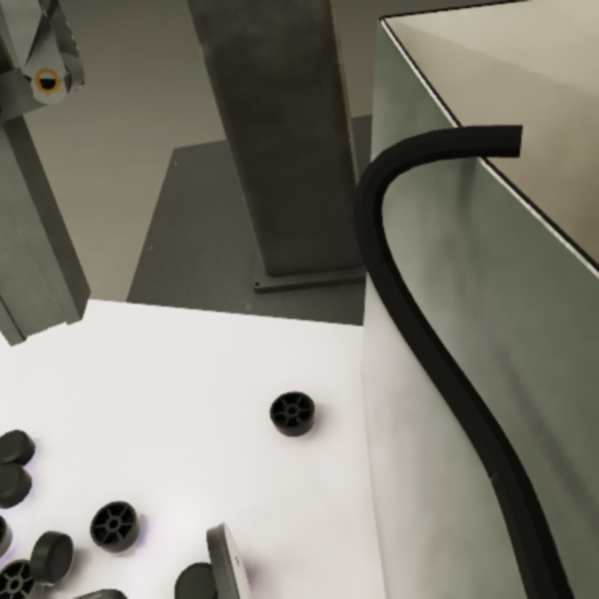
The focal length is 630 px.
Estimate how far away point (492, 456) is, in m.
0.079
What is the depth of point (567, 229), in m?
0.204
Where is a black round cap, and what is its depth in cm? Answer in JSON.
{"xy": [108, 527], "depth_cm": 29.6}
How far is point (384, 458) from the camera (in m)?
0.224
